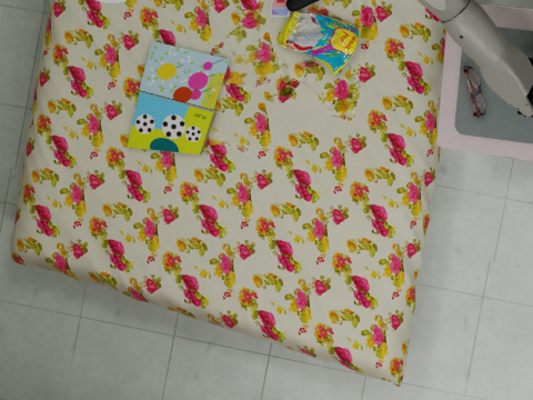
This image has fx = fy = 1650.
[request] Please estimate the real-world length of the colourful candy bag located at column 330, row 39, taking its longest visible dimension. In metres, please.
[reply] 0.21 m
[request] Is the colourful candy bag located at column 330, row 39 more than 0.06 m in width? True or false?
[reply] true
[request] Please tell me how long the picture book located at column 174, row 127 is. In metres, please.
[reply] 0.22 m
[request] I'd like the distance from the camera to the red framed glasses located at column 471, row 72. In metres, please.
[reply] 4.39 m
